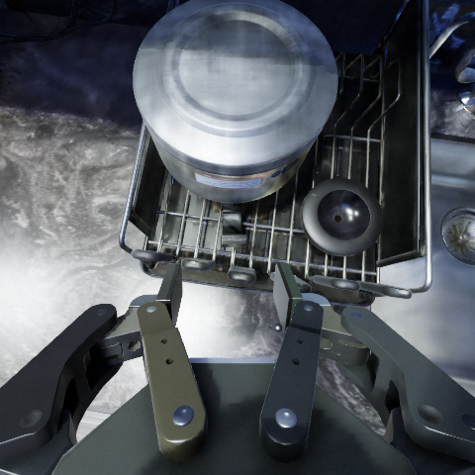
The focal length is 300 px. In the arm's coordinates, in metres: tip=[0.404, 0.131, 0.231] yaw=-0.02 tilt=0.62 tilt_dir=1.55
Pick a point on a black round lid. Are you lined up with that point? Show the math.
Black round lid: pixel (341, 225)
Going straight down, the gripper lands at: (225, 293)
Error right in the picture ~ 0.136 m
Error up in the picture ~ 0.075 m
Picture right, in the arm's axes = (cos(yaw), sin(yaw)) = (cos(-0.02), sin(-0.02)) = (1.000, -0.020)
Picture up, in the arm's axes = (-sin(yaw), cos(yaw)) = (0.020, 1.000)
Move = error right * picture right + error up * picture up = 0.136 * (1.000, -0.020) + 0.075 * (0.020, 1.000) = (0.138, 0.072) m
Target = tip + move = (0.404, 0.131) + (0.138, 0.072) = (0.542, 0.203) m
Distance to move = sqrt(0.138**2 + 0.072**2) = 0.156 m
Lined up (within 0.02 m)? 0.156 >= 0.02, so no
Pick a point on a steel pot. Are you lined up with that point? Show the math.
Steel pot: pixel (220, 81)
Going straight down, the gripper lands at: (225, 293)
Error right in the picture ~ -0.005 m
Error up in the picture ~ 0.152 m
Picture right, in the arm's axes = (cos(yaw), sin(yaw)) = (cos(-0.02), sin(-0.02)) = (1.000, -0.020)
Picture up, in the arm's axes = (-sin(yaw), cos(yaw)) = (0.020, 1.000)
Move = error right * picture right + error up * picture up = -0.005 * (1.000, -0.020) + 0.152 * (0.020, 1.000) = (-0.002, 0.152) m
Target = tip + move = (0.404, 0.131) + (-0.002, 0.152) = (0.402, 0.283) m
Distance to move = sqrt((-0.002)**2 + 0.152**2) = 0.152 m
Lined up (within 0.02 m)? 0.152 >= 0.02, so no
